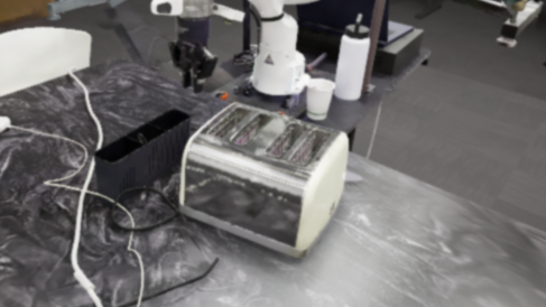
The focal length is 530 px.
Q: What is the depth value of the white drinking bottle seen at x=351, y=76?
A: 1.74 metres.
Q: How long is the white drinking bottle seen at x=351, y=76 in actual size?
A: 0.28 metres.
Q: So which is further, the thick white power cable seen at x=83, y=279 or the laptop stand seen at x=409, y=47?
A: The laptop stand.
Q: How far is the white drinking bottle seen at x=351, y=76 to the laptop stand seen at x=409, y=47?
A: 0.48 metres.
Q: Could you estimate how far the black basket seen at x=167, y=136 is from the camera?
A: 1.15 metres.
